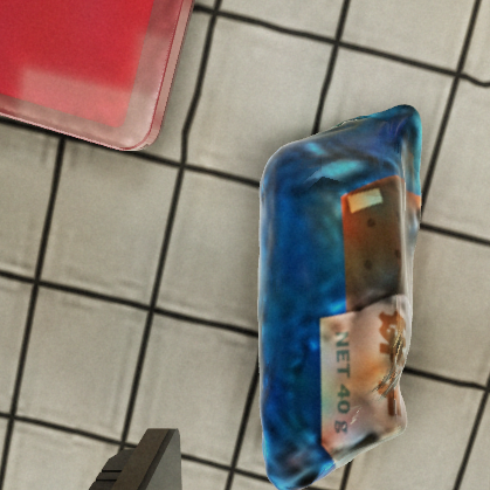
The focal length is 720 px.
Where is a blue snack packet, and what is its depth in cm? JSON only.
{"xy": [333, 188], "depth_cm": 18.6}
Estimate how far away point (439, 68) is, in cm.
21.7
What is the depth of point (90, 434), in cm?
23.9
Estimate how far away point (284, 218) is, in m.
0.188
